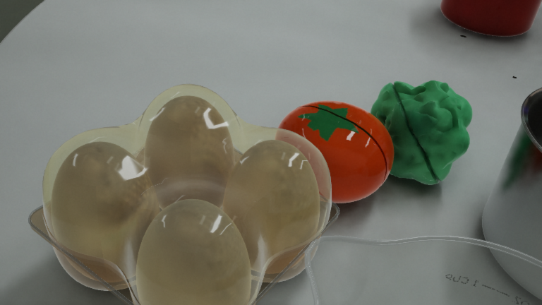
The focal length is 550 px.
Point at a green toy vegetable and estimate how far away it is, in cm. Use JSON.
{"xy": [416, 128], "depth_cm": 28.2}
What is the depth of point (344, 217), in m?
0.280
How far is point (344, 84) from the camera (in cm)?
38.4
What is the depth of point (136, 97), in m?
0.351
